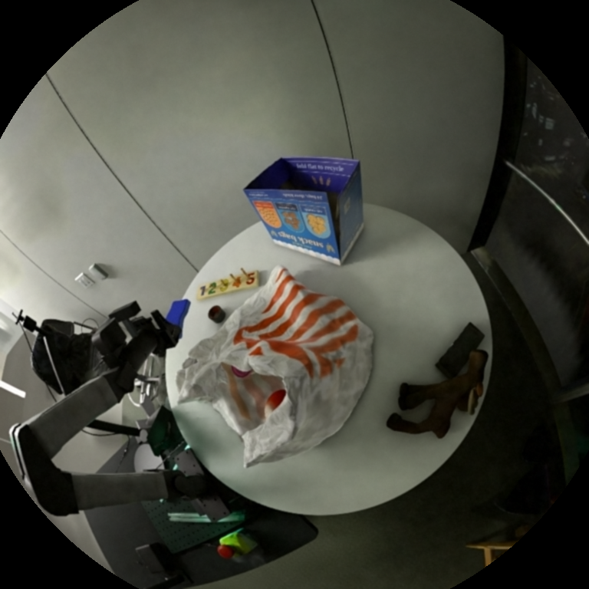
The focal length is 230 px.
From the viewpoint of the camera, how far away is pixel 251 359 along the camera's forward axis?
13.83 inches

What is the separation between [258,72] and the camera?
527 millimetres

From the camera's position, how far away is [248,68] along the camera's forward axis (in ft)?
1.67

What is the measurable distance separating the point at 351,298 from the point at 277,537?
25.55 inches

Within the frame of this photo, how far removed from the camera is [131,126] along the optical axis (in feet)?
1.80

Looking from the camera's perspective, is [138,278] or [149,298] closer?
[138,278]

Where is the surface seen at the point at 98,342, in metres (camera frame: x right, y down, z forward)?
(-0.373, 0.091, 0.318)

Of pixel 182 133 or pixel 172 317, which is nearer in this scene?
pixel 172 317

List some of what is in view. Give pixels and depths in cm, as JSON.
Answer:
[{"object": "wooden peg toy", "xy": [233, 284], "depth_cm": 67.2}, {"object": "blue block", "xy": [172, 317], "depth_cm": 57.5}, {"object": "plastic bag", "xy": [309, 336], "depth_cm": 45.9}, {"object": "whiteboard eraser", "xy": [472, 342], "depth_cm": 37.3}]

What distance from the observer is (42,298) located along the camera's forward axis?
102.5cm

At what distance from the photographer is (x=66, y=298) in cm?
111.7

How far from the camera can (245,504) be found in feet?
1.27

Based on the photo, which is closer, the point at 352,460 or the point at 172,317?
the point at 352,460

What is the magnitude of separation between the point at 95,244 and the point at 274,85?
1.17m

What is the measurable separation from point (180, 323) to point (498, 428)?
187.0 cm

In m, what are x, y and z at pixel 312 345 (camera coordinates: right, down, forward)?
(0.032, 0.091, 0.400)

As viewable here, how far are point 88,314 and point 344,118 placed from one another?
2141mm

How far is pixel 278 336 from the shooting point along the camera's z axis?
0.49 meters
